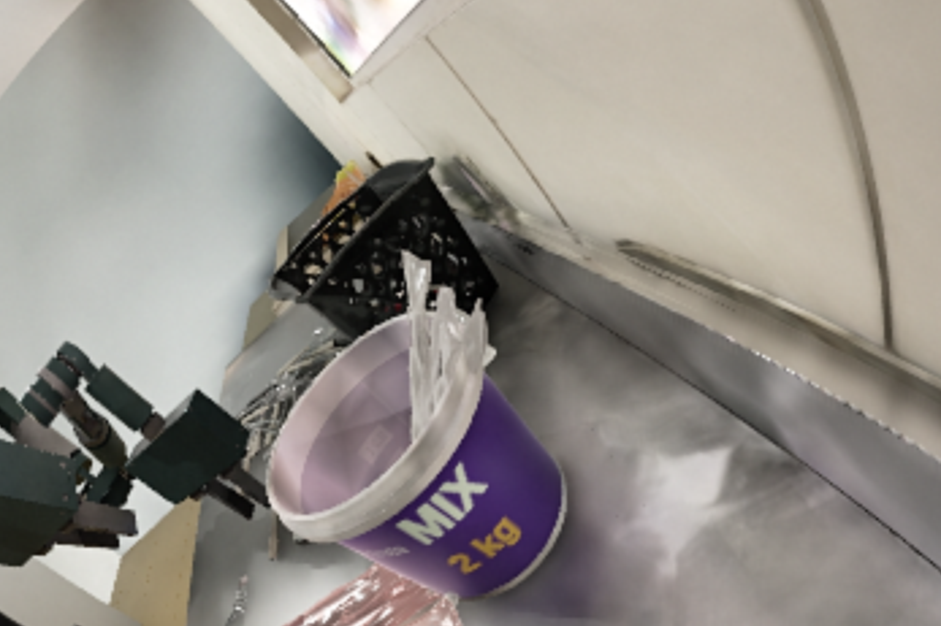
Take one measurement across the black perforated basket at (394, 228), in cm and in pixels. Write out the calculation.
Real span: about 21.4 cm
Edges: (306, 304), (460, 223)
Span in the image = sqrt((460 - 306)^2 + (304 - 223)^2) = 174 px
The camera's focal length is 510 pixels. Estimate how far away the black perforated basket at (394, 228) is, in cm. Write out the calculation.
Depth = focal length * real span / span in the image = 510 * 21.4 / 174 = 62.7 cm
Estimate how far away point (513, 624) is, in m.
0.317
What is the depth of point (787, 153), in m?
0.150
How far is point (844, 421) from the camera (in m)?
0.180
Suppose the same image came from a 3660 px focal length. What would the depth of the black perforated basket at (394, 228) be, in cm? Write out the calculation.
Depth = focal length * real span / span in the image = 3660 * 21.4 / 174 = 450.1 cm
